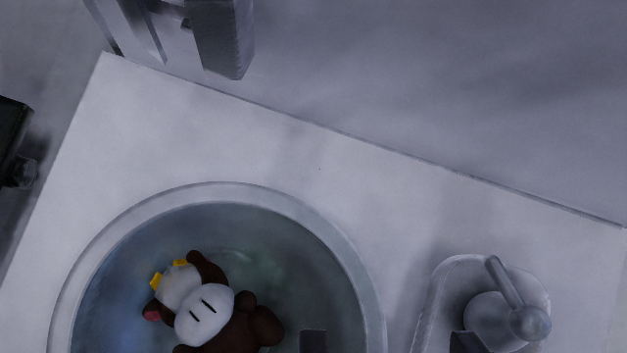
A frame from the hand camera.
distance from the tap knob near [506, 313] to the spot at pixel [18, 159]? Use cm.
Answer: 61.1 centimetres
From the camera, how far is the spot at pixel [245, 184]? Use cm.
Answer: 30.8 centimetres
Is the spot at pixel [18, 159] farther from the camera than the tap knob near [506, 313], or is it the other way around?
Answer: the spot at pixel [18, 159]
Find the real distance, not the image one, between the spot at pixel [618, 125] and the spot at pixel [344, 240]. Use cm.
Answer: 14.3 centimetres
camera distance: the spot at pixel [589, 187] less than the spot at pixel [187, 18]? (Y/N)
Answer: N
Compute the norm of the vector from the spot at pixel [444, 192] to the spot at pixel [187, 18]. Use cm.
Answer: 16.2 centimetres
